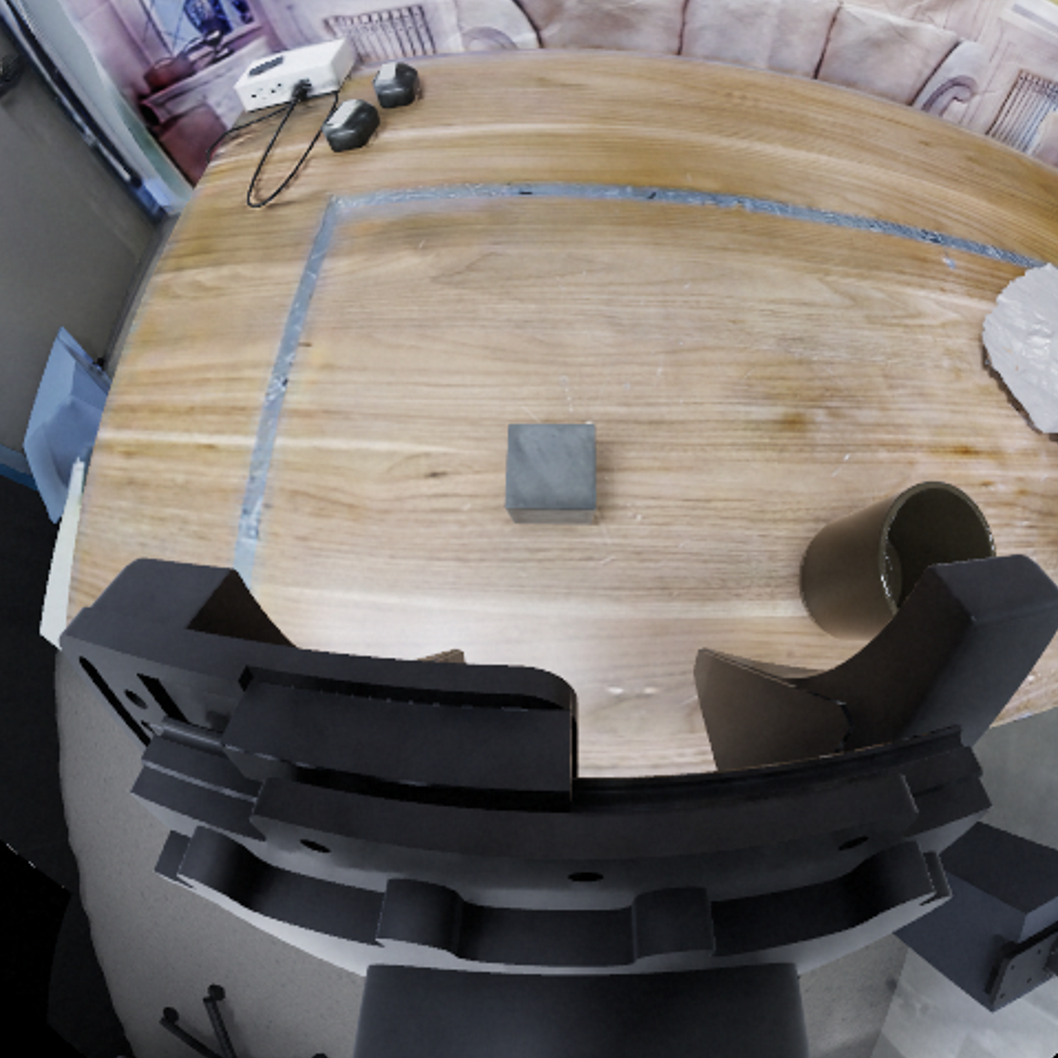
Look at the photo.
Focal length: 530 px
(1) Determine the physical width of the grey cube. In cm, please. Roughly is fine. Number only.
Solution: 5
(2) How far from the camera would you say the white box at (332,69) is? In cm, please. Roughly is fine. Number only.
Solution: 46
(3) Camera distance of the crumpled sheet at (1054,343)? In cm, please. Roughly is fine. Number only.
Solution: 38
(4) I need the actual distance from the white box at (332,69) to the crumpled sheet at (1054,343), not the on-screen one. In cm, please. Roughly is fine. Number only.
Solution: 85
